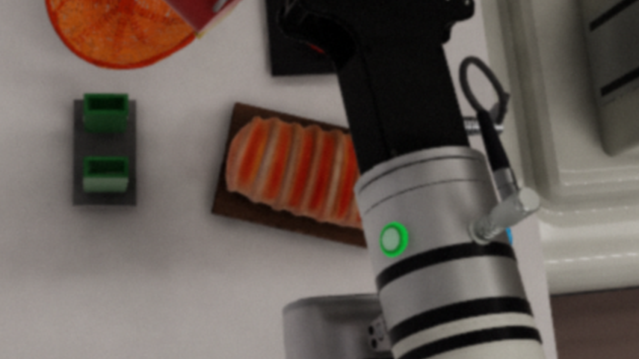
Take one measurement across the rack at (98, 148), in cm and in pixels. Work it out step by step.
True size ≈ 4.3 cm
Edge pixels: (74, 150), (135, 150)
Apparent size = 135 - 74 = 61 px
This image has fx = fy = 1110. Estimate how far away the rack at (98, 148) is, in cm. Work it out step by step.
Depth = focal length * true size / apparent size = 1110 * 4.3 / 61 = 78.2 cm
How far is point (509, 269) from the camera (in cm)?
43.3
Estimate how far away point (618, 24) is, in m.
1.185
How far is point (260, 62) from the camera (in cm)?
80.6
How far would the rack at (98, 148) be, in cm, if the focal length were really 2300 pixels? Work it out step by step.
Depth = focal length * true size / apparent size = 2300 * 4.3 / 61 = 162.1 cm
